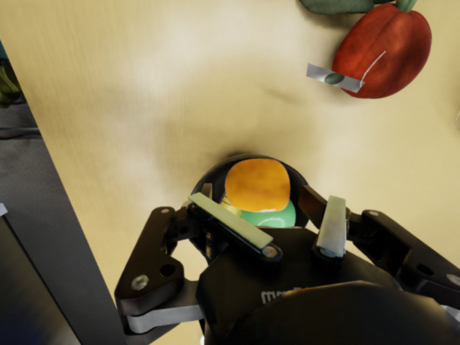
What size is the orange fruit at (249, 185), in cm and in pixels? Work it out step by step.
Actual size ≈ 6.6 cm
Edges: (224, 185), (289, 185)
Apparent size = 289 − 224 = 65 px
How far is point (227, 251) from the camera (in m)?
0.08
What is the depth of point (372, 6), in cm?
16.6
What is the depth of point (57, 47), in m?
0.19
